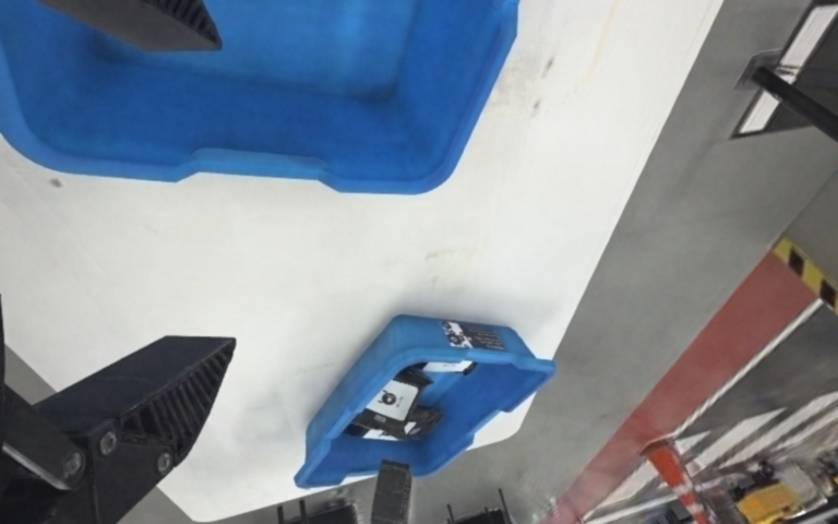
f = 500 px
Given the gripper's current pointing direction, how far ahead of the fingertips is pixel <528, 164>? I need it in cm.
Around 28.4 centimetres.

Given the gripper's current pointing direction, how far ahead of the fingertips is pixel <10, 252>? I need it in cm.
Around 15.5 centimetres.

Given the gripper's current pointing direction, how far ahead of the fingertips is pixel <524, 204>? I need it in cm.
Around 31.9 centimetres.

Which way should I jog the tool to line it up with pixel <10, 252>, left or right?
Left.

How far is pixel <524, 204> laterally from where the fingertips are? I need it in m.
Right by 0.152 metres.

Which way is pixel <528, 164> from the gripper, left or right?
Right.

